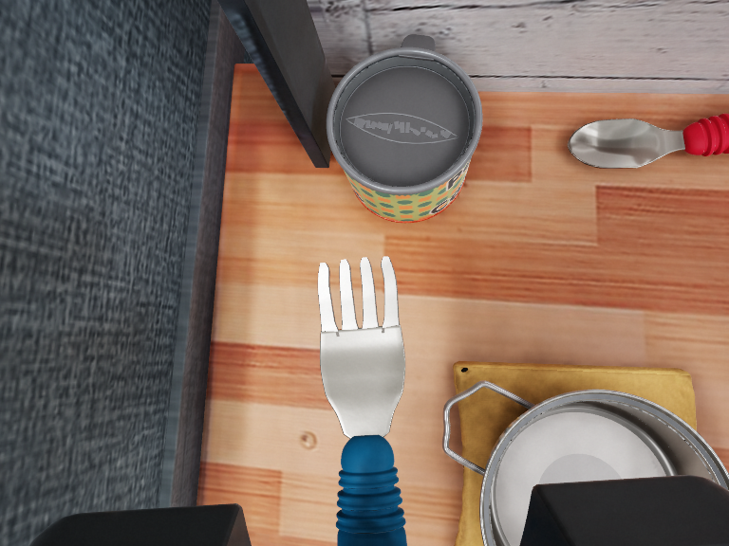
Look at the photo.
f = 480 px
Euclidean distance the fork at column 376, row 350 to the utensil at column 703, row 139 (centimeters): 20.6
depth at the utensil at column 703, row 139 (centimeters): 23.9
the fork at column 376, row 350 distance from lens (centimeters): 15.1
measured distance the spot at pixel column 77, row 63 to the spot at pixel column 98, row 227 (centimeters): 5.9
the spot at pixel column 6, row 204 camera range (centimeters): 14.5
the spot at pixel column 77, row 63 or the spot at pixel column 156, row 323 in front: spot at pixel column 77, row 63
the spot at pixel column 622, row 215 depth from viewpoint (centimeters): 25.2
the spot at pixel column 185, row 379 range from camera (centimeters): 24.5
